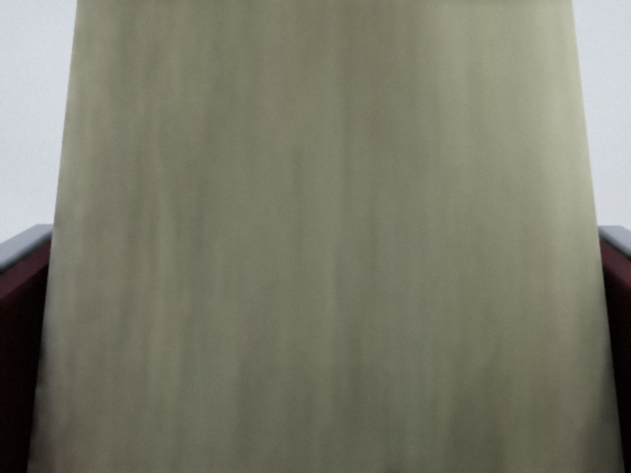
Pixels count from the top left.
closest to lens, the spot at pixel (527,432) or the spot at pixel (619,9) ... The spot at pixel (527,432)
the spot at pixel (75,332) z distance from camera ... 0.047 meters
camera range to the spot at pixel (563,380) ... 0.044 meters
spatial distance the spot at pixel (385,189) to the spot at pixel (619,9) ... 0.181 meters
viewer distance to the spot at pixel (120,230) ... 0.046 meters
camera range to the spot at pixel (385,189) ... 0.042 meters
range to the spot at pixel (378,111) ... 0.044 meters
